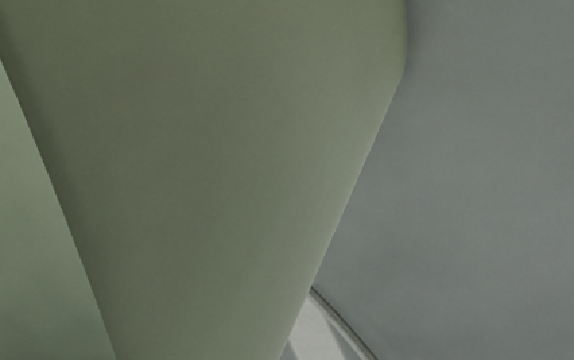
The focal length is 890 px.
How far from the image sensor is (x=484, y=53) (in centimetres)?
48.3

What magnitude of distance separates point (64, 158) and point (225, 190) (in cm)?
7.6

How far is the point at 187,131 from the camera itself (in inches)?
8.90

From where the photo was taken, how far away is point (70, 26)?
182mm

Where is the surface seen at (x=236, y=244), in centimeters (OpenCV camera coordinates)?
(-1.4, 1.8, 25.0)

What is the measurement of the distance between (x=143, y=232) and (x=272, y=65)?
0.102 m

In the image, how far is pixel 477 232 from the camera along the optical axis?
1.747ft

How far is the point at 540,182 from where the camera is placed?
50.7 cm

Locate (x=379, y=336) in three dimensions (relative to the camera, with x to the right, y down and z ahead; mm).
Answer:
(57, 98, 588)

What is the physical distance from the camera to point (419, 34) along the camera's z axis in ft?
1.602

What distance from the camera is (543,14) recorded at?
464mm

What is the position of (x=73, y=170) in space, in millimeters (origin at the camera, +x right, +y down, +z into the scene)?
(-43, -2, 177)

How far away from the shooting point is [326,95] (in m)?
0.338

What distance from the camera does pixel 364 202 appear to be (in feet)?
1.793
